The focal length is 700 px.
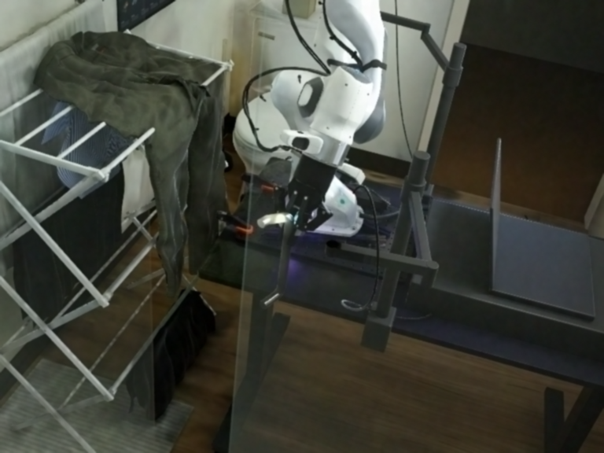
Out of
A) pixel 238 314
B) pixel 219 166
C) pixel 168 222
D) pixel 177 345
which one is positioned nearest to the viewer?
pixel 168 222

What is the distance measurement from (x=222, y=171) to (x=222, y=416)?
0.81 meters

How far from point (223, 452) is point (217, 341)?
1.738 feet

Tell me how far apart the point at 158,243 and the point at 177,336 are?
49.4 cm

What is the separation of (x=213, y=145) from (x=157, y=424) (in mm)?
913

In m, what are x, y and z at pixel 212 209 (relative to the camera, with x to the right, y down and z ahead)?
(-0.276, -0.052, 2.154)

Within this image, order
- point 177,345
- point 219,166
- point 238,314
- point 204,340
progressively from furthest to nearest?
point 238,314 → point 204,340 → point 177,345 → point 219,166

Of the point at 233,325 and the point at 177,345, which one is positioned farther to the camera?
the point at 233,325

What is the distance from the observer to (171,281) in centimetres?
196.8

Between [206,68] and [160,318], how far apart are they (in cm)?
104.5

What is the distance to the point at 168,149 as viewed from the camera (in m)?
1.72

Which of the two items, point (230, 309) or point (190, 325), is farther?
point (230, 309)

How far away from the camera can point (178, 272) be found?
6.635 ft

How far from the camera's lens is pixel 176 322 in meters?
2.20

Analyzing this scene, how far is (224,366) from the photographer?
8.086 feet

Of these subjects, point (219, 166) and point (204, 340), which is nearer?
point (219, 166)

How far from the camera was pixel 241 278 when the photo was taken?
1715 mm

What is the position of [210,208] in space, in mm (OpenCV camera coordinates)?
(-281, -57, 2142)

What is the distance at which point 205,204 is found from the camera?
6.859ft

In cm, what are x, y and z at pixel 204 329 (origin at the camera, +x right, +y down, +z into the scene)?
(-34.8, 37.0, 249.7)

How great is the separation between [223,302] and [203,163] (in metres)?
0.85

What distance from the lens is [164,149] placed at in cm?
170.9

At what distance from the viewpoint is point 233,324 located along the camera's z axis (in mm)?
2632
